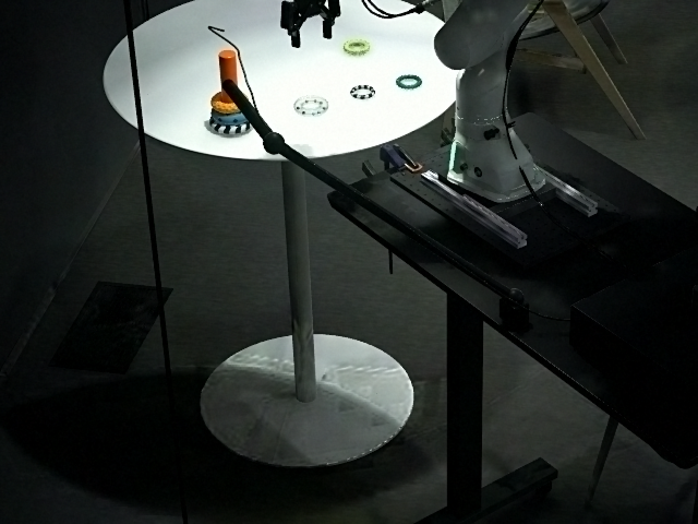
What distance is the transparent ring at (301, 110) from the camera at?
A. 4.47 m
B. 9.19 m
A
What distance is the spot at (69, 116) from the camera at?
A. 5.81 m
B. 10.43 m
A
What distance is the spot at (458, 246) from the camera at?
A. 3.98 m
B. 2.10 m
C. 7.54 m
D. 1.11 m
A
